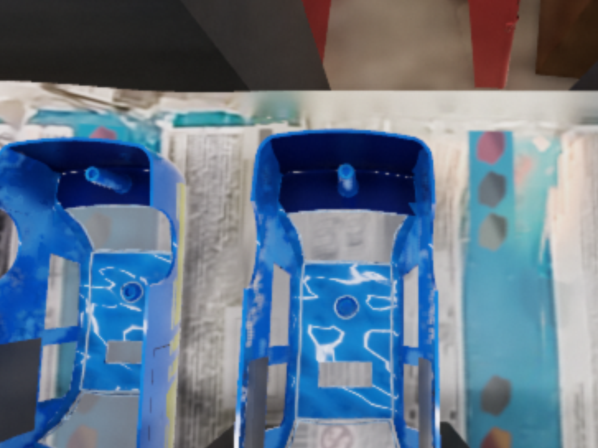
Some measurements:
[request] What is the depth value of point [490, 211], in cm?
[reply] 16.6 cm.
[request] Of point [219, 149] and point [340, 18], which one is farther from the camera?
[reply] Point [340, 18].
[request] Nearer to camera: point [83, 198], or point [289, 4]?
[reply] Point [83, 198].
[request] How far back from the lens is point [509, 257], in cm?
[reply] 16.2 cm.
